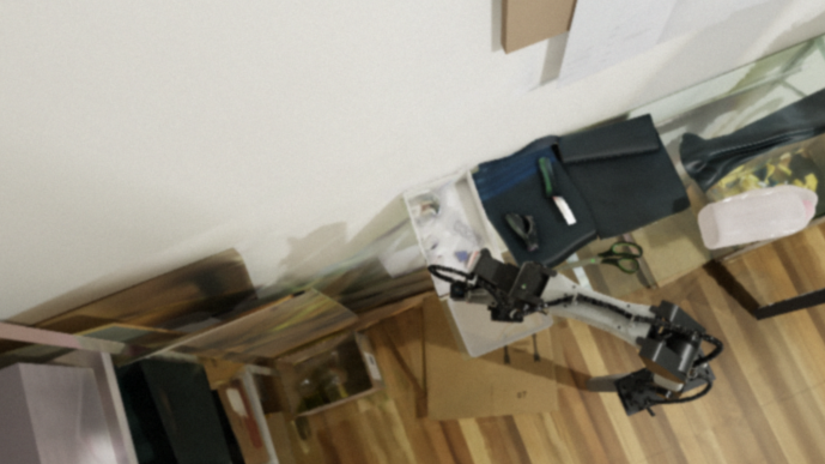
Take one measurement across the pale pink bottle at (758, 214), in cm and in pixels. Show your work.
Physical size ≈ 10.9 cm
Endpoints: (754, 189), (763, 239)
Size in the image = sqrt((763 - 754)^2 + (239 - 189)^2) = 51 px
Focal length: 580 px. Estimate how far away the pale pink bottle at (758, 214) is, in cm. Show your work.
Depth = focal length * physical size / size in the image = 580 * 10.9 / 51 = 124.0 cm
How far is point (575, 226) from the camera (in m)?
1.325
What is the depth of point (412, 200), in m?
1.350
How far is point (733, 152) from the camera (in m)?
1.361
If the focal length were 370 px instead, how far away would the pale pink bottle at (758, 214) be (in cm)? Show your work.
Depth = focal length * physical size / size in the image = 370 * 10.9 / 51 = 79.1 cm
